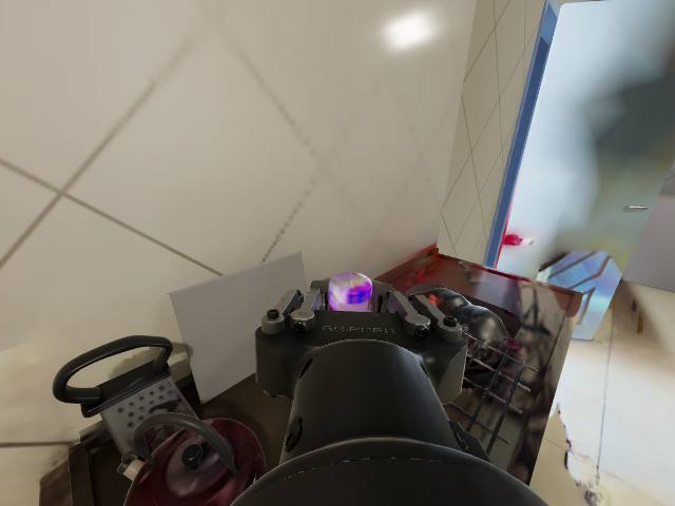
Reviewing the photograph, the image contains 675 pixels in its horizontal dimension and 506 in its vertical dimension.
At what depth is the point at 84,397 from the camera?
0.339 m

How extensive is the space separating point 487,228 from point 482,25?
3.837 ft

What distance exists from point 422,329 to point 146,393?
453mm

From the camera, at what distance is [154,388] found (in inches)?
15.54

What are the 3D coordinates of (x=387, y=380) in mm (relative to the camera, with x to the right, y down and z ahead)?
(13, 34, 72)

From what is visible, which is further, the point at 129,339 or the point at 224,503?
the point at 129,339

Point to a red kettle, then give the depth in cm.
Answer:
(246, 444), 38.0 cm

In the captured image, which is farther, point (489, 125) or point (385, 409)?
point (489, 125)

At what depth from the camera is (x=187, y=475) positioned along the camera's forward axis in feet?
1.085

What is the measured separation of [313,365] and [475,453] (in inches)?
1.88

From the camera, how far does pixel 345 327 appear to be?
0.126m

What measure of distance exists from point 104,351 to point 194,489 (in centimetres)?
20.5

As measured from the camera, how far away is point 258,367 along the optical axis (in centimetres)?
11.7

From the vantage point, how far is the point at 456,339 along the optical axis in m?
0.115

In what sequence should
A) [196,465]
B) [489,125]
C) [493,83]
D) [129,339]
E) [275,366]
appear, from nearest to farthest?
[275,366] < [196,465] < [129,339] < [493,83] < [489,125]

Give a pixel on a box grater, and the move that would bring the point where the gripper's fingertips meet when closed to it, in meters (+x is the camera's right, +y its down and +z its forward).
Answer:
[118, 411], offset (-0.315, 0.198, 0.132)

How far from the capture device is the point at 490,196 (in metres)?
1.722

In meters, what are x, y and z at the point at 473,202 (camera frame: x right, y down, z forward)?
(0.744, -0.276, 1.515)

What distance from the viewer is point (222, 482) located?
0.331 m
